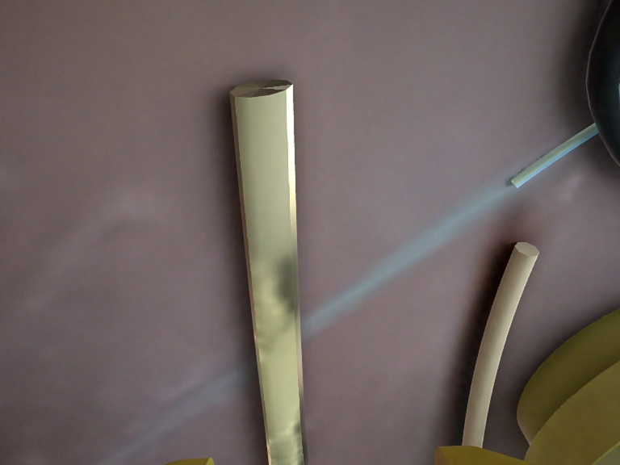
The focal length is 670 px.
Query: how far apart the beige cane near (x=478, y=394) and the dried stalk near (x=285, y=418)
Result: Approximately 0.059 m.
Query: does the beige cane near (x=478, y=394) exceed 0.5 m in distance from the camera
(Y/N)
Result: N.
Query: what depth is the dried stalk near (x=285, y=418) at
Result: Approximately 0.186 m.
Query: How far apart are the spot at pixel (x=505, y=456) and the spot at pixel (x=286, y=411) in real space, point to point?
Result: Approximately 0.106 m.
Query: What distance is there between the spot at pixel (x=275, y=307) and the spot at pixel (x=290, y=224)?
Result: Approximately 0.024 m.
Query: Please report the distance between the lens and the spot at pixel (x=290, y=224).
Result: Approximately 0.143 m.
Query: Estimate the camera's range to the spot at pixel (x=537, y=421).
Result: Approximately 0.218 m.
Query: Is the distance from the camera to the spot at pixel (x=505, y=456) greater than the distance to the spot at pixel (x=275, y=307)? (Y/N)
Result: N.
